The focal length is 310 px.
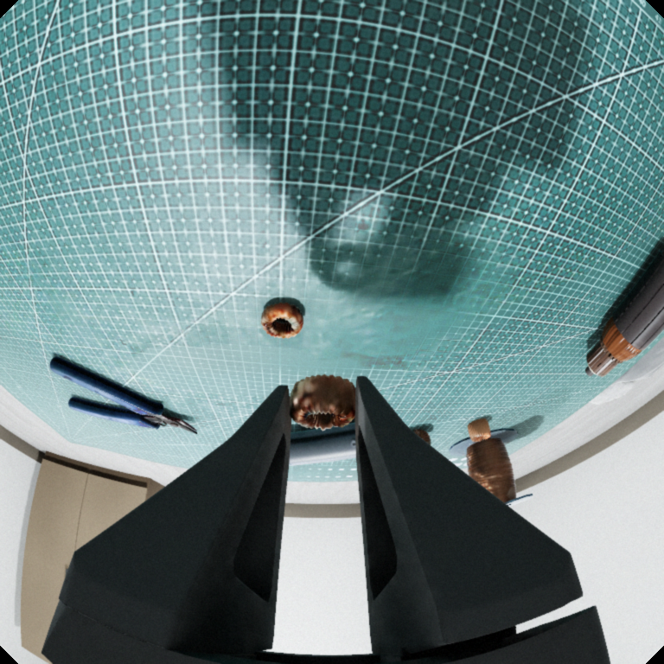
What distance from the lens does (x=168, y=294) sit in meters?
0.121

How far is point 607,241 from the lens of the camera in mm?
97

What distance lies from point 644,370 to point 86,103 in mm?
1210

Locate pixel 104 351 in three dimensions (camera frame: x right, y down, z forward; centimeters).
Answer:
(-13.5, 1.2, 15.3)

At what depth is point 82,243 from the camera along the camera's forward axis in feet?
0.314

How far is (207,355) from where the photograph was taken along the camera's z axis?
6.15 inches

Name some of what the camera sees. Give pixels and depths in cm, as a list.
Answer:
- motor armature (628, 329): 11.5 cm
- small copper wire coil (285, 331): 13.2 cm
- blue handled cutting pliers (75, 373): 16.1 cm

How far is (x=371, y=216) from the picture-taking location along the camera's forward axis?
9.7 centimetres

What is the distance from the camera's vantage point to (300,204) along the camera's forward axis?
0.307 feet

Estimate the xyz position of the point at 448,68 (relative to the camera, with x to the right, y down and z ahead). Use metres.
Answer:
(0.031, -0.069, 0.058)

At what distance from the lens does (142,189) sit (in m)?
0.083

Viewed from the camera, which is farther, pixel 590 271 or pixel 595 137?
pixel 590 271

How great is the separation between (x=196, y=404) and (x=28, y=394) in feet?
0.709

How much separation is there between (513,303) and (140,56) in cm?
16.7

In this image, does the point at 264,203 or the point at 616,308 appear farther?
the point at 616,308

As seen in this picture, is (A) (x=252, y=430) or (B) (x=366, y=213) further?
(B) (x=366, y=213)

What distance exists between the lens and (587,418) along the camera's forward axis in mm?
1111

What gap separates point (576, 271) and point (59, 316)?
0.865 ft
